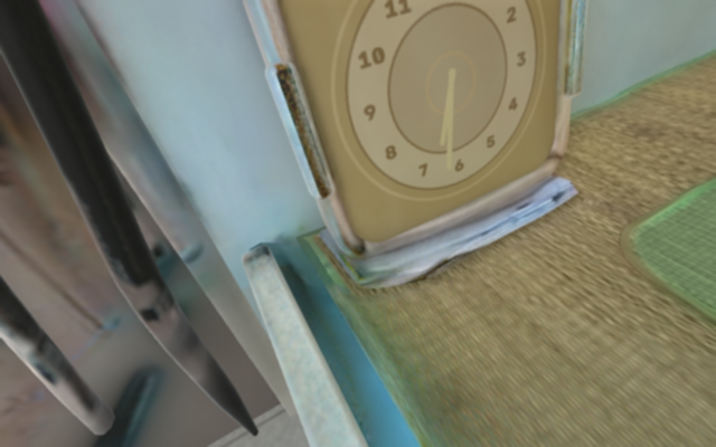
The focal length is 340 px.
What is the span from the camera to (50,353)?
1.101 ft

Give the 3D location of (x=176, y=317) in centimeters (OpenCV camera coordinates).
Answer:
(-19.4, 10.1, 36.6)

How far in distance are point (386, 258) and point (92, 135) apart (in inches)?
10.55

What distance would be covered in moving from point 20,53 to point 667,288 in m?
0.516

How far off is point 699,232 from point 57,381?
0.661 m

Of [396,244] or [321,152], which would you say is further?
[396,244]

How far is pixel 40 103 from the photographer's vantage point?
0.228 meters

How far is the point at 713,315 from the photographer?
276 mm

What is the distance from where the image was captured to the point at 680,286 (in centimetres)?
30.1

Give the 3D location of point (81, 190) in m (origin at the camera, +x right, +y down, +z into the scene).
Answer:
(-0.212, -0.025, 0.262)

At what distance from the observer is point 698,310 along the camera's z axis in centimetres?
28.2

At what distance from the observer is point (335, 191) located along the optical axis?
0.313m

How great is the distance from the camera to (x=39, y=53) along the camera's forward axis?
0.718ft

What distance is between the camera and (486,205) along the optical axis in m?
0.397

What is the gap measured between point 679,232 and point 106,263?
0.551 m

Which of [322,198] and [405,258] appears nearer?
[322,198]

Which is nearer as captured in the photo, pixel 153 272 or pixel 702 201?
pixel 153 272
